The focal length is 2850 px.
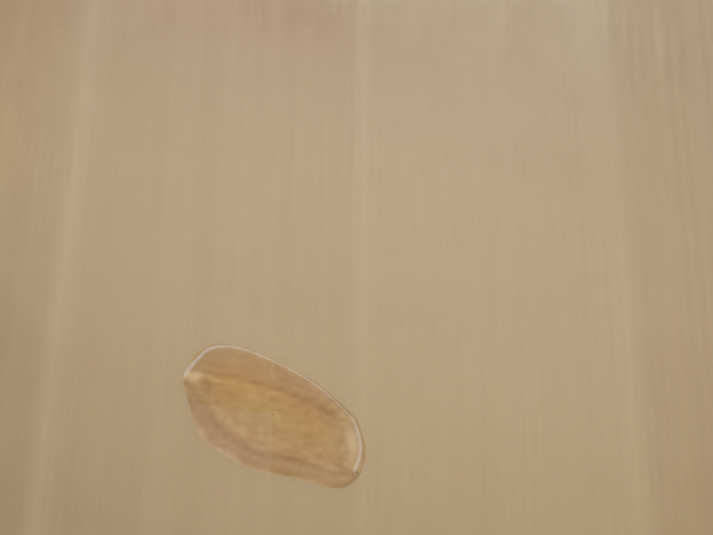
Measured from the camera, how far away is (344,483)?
86.1 cm

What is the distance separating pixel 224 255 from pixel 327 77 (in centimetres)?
9.6

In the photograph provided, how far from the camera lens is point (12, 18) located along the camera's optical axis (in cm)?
96.7

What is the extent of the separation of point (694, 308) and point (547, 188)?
6.6cm

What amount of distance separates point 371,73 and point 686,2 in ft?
0.441

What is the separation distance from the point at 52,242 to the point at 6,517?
11.0 centimetres

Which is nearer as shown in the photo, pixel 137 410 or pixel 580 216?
pixel 137 410

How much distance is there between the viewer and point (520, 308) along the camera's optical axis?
0.926 m

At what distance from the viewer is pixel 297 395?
2.886 ft

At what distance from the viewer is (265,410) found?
0.873 m

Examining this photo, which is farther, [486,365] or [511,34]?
[511,34]

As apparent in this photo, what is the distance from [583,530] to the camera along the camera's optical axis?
0.869 m

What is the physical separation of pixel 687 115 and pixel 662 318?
10.0 centimetres

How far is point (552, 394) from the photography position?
903 mm

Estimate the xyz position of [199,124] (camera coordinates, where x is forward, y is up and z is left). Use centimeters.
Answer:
(95.1, 4.8, 5.3)

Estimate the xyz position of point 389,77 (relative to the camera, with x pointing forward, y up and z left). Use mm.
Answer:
(986, 66, -11)

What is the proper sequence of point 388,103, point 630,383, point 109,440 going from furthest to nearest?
point 388,103 > point 630,383 > point 109,440

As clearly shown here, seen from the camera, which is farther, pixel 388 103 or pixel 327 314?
pixel 388 103

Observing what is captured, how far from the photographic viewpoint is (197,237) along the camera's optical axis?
917 mm

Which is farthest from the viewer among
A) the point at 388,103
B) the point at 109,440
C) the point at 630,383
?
the point at 388,103

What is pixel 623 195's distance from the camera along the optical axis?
97.1cm

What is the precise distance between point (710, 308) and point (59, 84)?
0.229 m

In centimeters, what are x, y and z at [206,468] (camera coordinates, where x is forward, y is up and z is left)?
(85.4, -6.0, 4.5)
